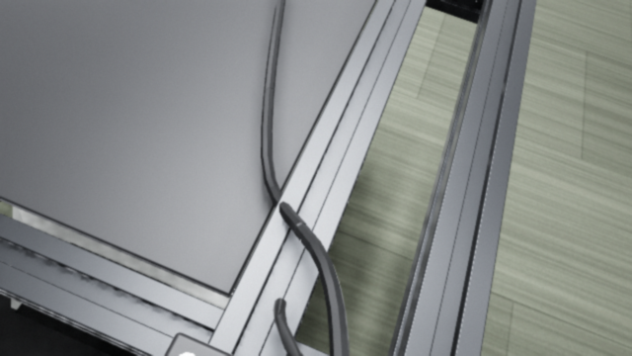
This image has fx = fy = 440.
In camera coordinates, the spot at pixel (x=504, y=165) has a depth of 22.7 cm.
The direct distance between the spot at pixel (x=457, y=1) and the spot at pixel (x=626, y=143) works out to 123.3 cm.
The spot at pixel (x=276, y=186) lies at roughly 21.3 cm from the camera.
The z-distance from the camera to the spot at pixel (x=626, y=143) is 130.6 cm.
